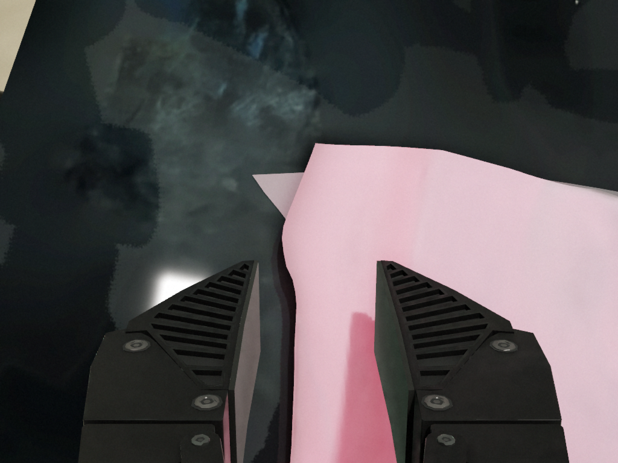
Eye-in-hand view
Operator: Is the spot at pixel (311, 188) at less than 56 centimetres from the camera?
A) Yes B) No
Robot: A) Yes
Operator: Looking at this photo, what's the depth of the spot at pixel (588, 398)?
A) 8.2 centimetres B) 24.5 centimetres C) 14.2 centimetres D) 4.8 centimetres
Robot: B) 24.5 centimetres
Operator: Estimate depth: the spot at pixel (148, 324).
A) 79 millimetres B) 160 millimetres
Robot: B) 160 millimetres
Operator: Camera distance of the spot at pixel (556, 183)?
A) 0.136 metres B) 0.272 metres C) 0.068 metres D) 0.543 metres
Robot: B) 0.272 metres
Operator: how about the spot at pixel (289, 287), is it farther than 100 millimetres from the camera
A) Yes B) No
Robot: A) Yes
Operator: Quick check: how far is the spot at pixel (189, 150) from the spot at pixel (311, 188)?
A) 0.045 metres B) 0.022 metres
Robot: A) 0.045 metres
